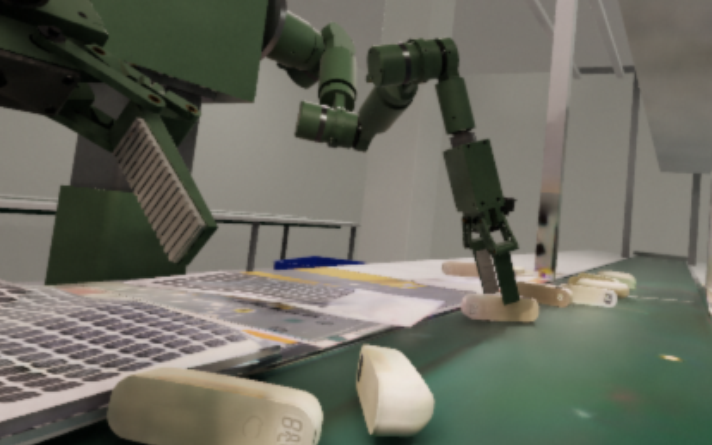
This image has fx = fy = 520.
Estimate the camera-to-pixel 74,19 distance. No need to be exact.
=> 25 centimetres.
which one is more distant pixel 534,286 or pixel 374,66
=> Pixel 534,286.
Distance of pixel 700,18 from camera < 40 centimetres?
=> Nope.
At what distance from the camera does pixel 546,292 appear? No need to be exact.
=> 91 centimetres.
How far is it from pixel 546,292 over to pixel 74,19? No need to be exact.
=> 84 centimetres.
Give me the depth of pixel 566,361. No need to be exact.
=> 53 centimetres.
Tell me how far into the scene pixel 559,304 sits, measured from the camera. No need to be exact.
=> 89 centimetres.
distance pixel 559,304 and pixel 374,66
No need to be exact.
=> 54 centimetres.
